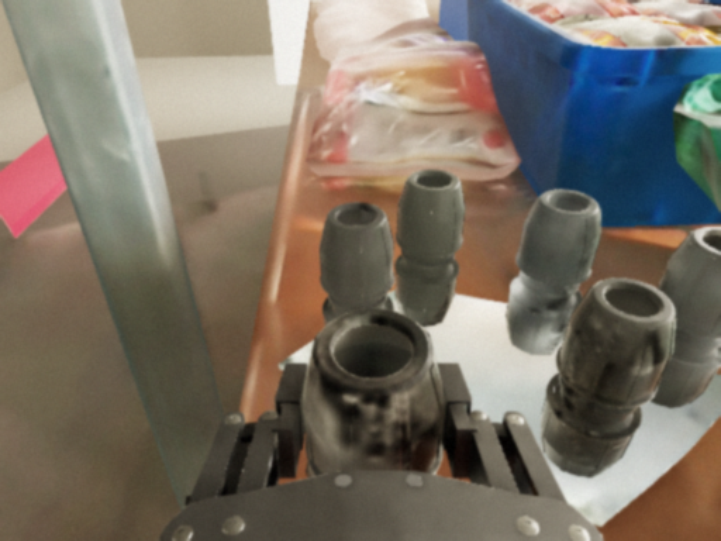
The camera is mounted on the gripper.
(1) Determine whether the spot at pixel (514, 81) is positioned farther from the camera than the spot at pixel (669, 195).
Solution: Yes
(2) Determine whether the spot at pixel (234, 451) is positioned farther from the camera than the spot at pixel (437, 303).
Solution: No
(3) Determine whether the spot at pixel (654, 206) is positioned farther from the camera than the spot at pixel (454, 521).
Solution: Yes
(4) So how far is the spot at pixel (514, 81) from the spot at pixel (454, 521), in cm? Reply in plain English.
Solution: Roughly 59.7 centimeters in a straight line.
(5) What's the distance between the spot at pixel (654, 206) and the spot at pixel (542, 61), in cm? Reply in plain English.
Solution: 18.0 centimeters
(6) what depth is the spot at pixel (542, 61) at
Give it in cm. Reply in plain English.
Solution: 50.1 centimeters or so.
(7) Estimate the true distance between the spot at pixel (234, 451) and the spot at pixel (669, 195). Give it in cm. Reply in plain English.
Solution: Around 49.6 centimeters, point to point.
